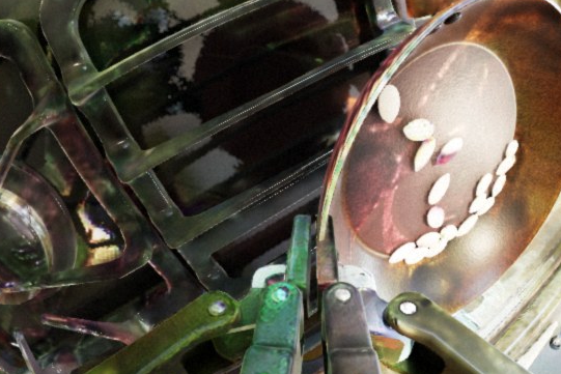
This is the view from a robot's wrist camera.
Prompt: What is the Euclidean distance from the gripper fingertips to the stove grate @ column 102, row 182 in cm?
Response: 13.0

